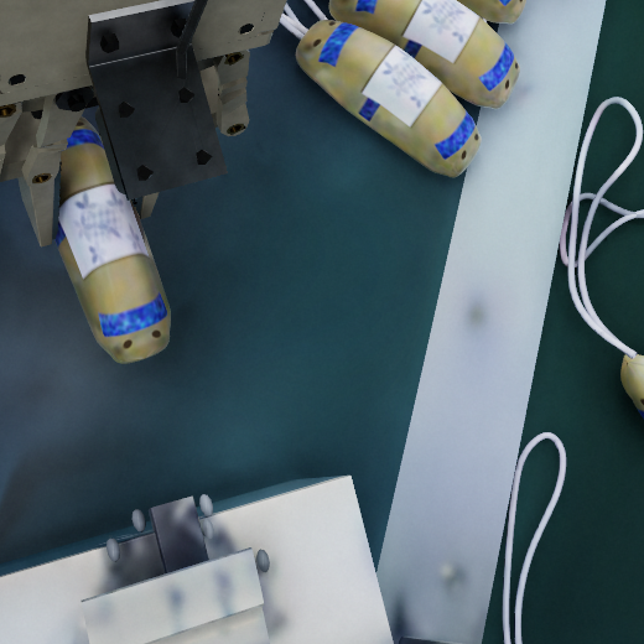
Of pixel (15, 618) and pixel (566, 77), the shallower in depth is pixel (15, 618).
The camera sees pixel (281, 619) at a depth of 14 inches.
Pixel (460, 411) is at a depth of 18 inches.
